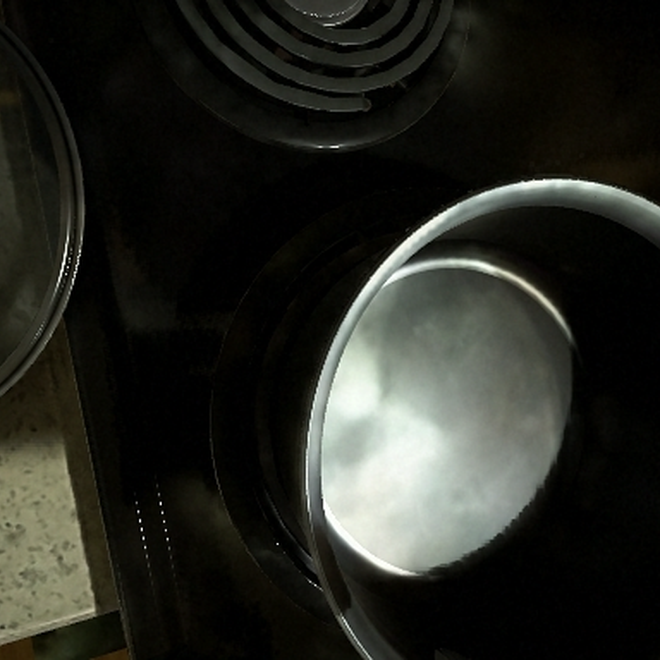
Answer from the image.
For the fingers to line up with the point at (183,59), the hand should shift 0.062 m to the left.
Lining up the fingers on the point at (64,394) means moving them 0.133 m to the left and 0.003 m up.
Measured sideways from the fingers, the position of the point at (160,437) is 0.072 m to the left.
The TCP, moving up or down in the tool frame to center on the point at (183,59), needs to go 0.164 m up.
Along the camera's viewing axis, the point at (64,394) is 0.286 m out.
